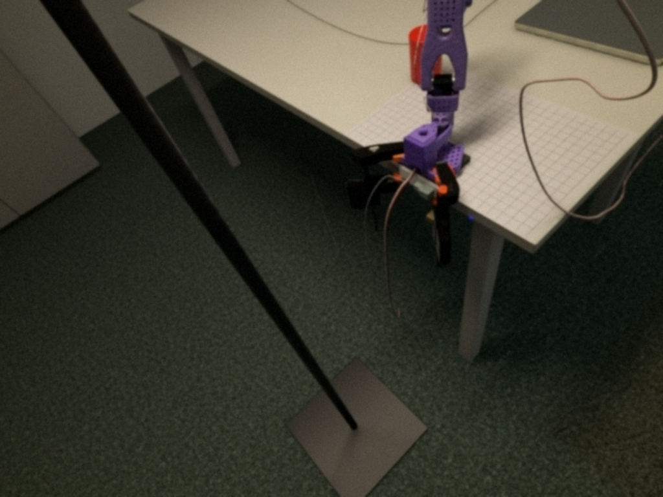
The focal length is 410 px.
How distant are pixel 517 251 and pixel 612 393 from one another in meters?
0.506

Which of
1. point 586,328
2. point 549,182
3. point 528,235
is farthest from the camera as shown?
point 586,328

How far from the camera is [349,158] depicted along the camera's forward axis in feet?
6.150

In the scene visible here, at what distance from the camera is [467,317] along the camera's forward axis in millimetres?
1042

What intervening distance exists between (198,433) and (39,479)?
0.532 m

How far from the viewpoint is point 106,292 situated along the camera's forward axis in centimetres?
170.3

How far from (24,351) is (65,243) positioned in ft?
1.757

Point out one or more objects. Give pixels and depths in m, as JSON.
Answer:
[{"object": "clamp", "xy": [394, 149], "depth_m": 0.721}, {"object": "cable", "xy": [398, 192], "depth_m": 0.738}]

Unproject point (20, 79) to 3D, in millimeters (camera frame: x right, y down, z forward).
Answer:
(-1333, -723, 1764)

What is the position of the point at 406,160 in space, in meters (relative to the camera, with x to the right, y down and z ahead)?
(0.130, -0.151, 0.708)

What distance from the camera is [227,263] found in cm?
166.1

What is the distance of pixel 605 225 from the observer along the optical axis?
1416 millimetres

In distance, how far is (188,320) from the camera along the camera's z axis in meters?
1.540

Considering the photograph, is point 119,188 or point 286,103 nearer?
point 286,103

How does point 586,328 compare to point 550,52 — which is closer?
point 550,52

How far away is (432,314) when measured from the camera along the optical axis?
1357 mm

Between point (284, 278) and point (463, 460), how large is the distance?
2.746ft

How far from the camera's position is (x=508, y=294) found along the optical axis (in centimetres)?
134.3
